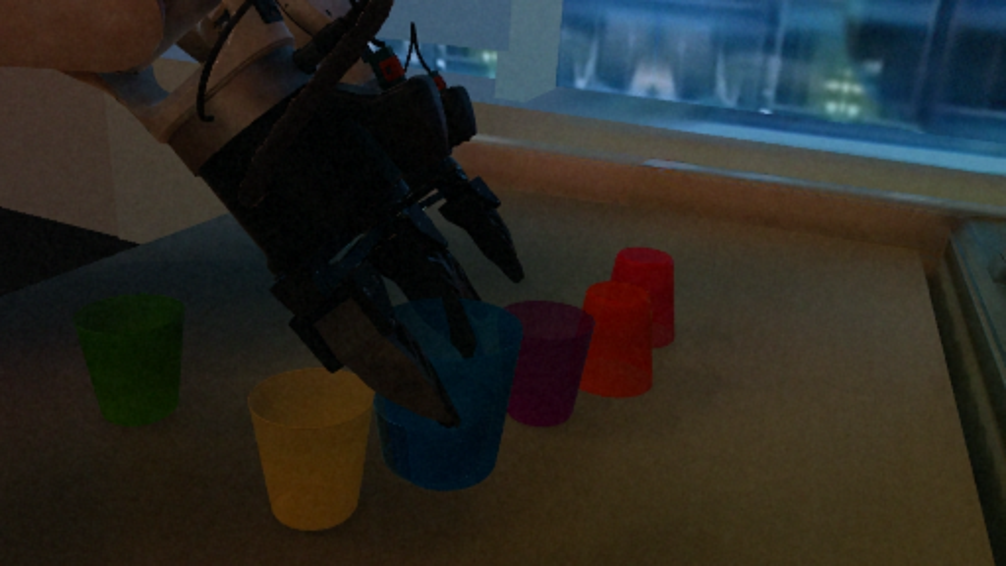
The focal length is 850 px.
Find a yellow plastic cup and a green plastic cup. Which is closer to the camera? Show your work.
Yellow plastic cup: pixel (313, 478), depth ≈ 51.6 cm
Green plastic cup: pixel (140, 342), depth ≈ 61.1 cm
Compare the depths: 51.6 < 61.1
Closer: yellow plastic cup
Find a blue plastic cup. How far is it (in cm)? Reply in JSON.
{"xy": [486, 380], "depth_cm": 41.4}
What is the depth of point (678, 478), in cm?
61.7
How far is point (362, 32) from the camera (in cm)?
35.0
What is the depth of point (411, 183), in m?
0.624
